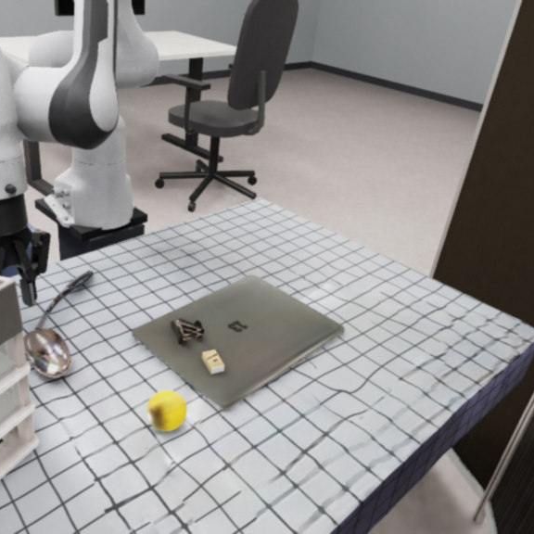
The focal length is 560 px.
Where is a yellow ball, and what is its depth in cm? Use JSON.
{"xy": [159, 411], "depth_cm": 71.3}
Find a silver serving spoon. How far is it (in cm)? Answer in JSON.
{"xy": [44, 353], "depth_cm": 84.9}
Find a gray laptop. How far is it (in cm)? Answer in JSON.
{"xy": [245, 324], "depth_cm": 94.1}
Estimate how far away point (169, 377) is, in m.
0.829
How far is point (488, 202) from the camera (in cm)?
141.5
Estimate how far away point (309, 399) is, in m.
0.816
